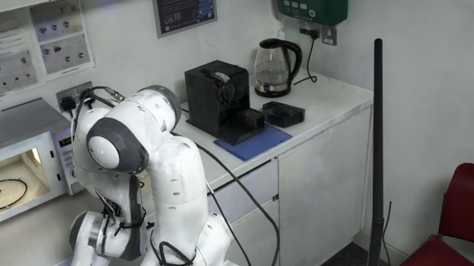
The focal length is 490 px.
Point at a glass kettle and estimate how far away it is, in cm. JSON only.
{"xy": [277, 68], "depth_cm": 214.5}
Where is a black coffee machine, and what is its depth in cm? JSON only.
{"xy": [230, 97], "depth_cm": 183.3}
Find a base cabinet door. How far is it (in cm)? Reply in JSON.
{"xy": [322, 200], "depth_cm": 218.6}
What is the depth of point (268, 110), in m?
2.024
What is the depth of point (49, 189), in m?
1.606
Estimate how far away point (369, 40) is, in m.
2.098
